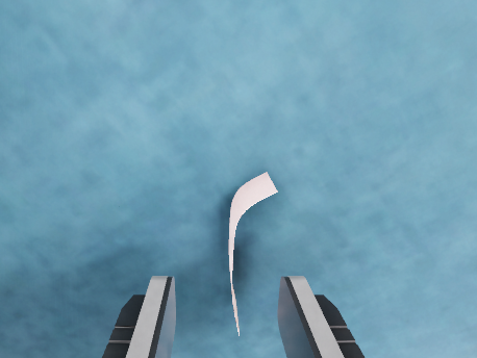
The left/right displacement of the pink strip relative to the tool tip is 1.1 centimetres right.
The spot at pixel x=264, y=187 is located 4.2 centimetres from the end effector's fingertips.
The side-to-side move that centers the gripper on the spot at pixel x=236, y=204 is 0.5 centimetres right.
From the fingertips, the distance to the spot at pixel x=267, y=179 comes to 4.7 centimetres.
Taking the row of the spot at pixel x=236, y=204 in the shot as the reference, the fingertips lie below it.
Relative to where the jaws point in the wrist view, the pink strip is 3.1 centimetres up.
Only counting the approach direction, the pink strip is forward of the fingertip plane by 2.6 centimetres.
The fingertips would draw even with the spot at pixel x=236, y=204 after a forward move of 2.6 centimetres.
